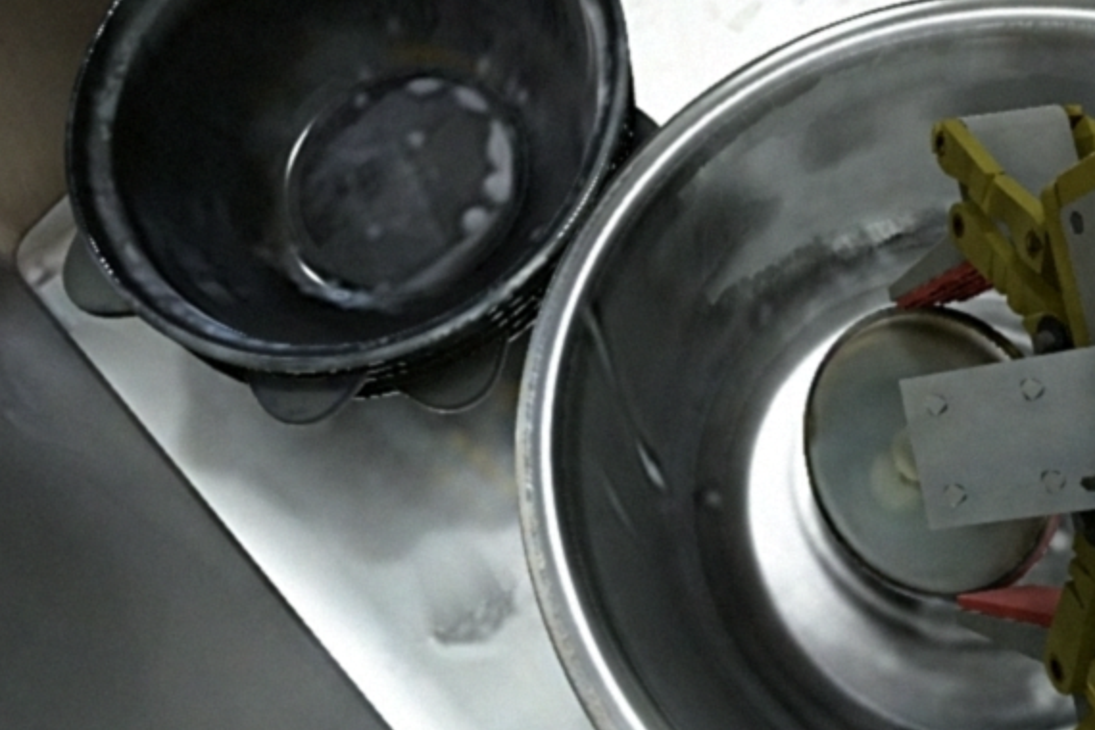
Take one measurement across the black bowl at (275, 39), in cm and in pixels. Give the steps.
Physical span ≈ 19.6 cm
Edges: (69, 104), (625, 112)
Span in pixels = √((625 - 69)² + (112 - 104)²) = 556 px
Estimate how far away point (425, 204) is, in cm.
42.3
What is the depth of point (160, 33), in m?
0.402
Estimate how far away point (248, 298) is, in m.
0.402
